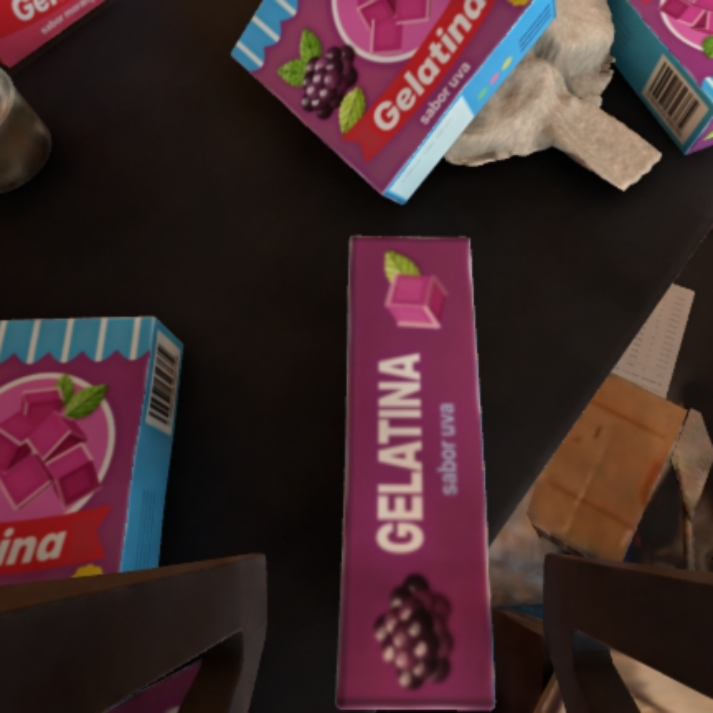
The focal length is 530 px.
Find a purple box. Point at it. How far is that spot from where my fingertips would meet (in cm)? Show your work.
Where the fingertips would meet: at (404, 591), depth ~ 9.4 cm
Purple box: at (413, 553), depth ~ 9.3 cm
Ahead = object depth - fingertip depth = 9.3 - 9.4 = -0.1 cm
Right of the fingertips ~ 0.1 cm
Down from the fingertips ~ -0.7 cm
Distance = sqrt(ahead**2 + right**2 + down**2) = sqrt((-0.1)**2 + 0.1**2 + (-0.7)**2) = 0.7 cm
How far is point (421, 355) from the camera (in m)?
0.106
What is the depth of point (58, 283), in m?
0.212
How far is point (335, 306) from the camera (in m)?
0.208
